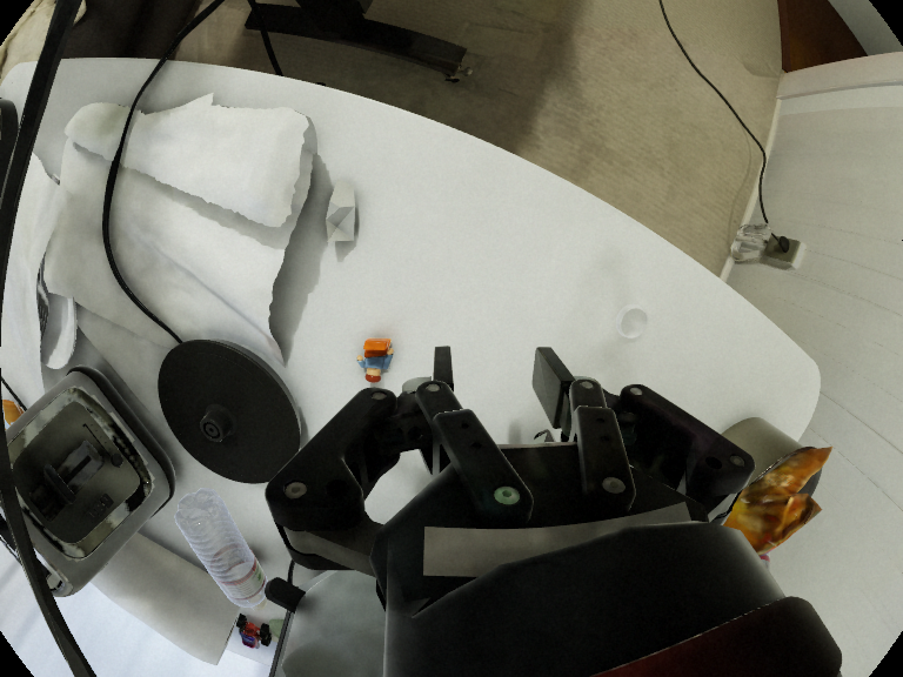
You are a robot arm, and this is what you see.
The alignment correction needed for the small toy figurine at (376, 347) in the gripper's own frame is 6.6 centimeters left and 2.0 centimeters down.
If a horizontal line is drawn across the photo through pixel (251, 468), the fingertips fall above it.
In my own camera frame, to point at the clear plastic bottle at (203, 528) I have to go down.
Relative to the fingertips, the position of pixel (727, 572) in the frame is lower.
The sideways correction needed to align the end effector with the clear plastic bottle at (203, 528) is 25.4 centimeters left.
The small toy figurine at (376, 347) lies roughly 10.2 centimeters from the fingertips.
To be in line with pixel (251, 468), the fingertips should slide 19.2 centimeters left.
